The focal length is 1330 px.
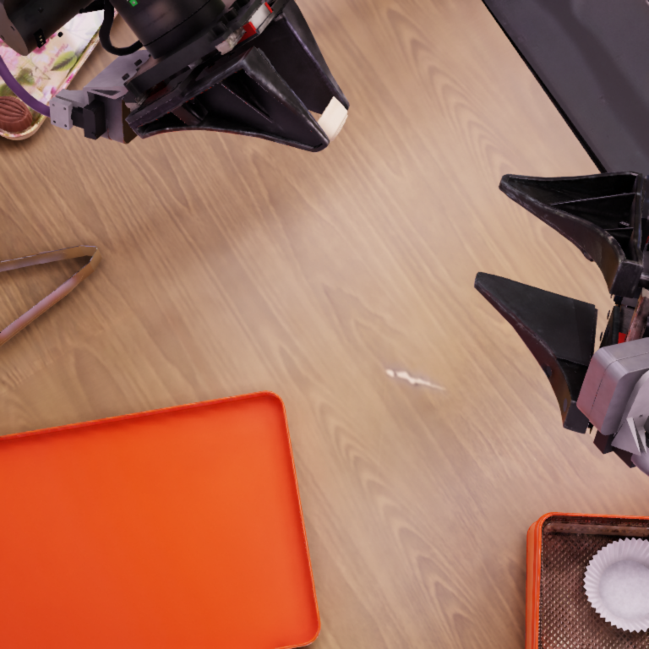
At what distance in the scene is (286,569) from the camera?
3.413 ft

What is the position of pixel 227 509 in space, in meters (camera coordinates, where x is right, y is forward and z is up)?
(-0.077, 1.055, -0.147)

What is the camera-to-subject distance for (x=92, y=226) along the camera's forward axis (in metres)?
1.121

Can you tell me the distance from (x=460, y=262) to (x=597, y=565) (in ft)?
0.885

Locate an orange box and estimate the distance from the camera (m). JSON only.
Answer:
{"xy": [533, 564], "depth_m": 0.989}

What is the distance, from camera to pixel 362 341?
1.089m

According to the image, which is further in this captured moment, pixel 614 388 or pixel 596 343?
pixel 596 343

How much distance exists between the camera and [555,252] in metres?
1.105

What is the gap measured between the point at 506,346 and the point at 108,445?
1.093 feet

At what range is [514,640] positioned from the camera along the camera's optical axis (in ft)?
3.355

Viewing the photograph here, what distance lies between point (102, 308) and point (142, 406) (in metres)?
0.091

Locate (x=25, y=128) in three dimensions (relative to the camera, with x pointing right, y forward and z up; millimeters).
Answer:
(-256, 1138, 168)

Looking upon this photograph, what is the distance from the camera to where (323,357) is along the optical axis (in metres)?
1.086

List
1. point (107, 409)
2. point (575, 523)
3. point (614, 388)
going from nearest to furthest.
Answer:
point (614, 388) → point (575, 523) → point (107, 409)

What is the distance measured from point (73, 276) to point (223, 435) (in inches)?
7.06

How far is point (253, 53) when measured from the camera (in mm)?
806

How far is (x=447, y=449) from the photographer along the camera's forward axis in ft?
3.488

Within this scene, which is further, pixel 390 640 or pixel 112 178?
pixel 112 178
